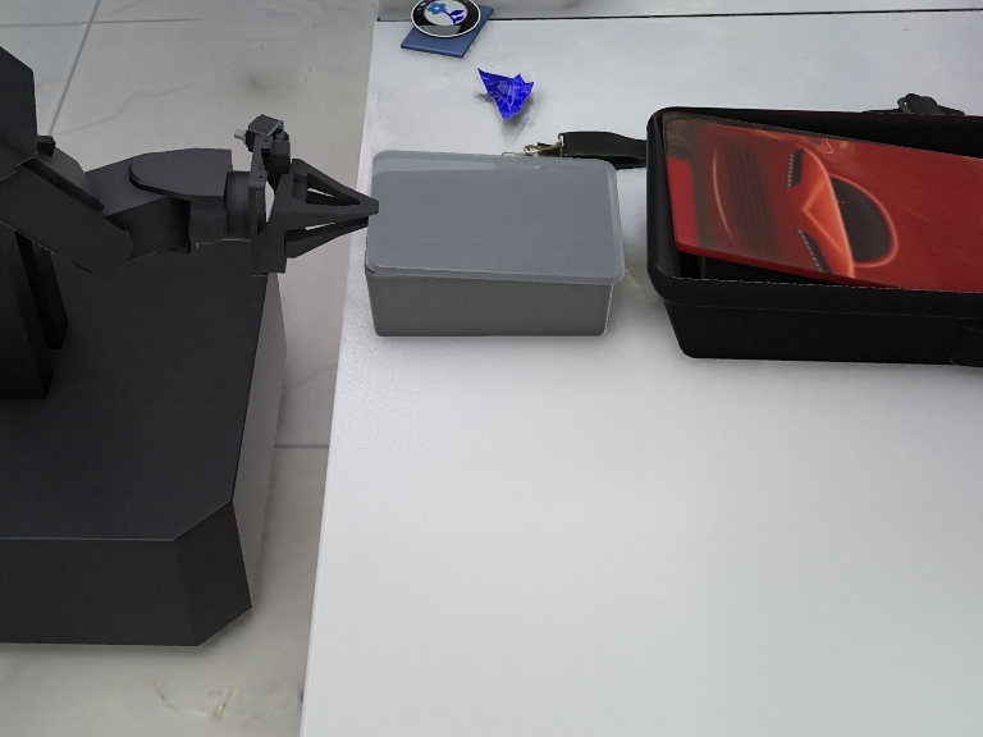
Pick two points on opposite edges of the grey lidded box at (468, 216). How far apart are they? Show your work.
Real span ≈ 19.4 cm
Edges: (379, 212), (620, 223)
Apparent span = √((620 - 379)² + (223 - 212)²) = 241 px
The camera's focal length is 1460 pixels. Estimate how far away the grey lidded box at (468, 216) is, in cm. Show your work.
Distance from the camera = focal length × real span / apparent span = 1460 × 19.4 / 241 = 117.5 cm
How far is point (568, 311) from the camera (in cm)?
116.9
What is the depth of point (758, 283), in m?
1.108
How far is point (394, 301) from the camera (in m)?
1.175
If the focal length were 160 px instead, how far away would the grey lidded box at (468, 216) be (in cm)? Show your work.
Distance from the camera = focal length × real span / apparent span = 160 × 19.4 / 241 = 12.9 cm
